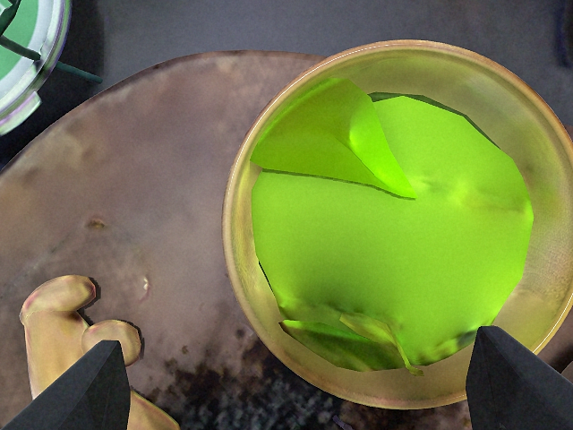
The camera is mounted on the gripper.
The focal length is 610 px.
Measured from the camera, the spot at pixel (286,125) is 20cm away.
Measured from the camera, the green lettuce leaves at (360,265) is 20cm away.
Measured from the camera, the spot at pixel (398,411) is 25cm away.
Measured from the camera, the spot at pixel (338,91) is 20cm away.
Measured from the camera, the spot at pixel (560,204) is 20cm away.
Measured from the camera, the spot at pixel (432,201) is 20cm away.
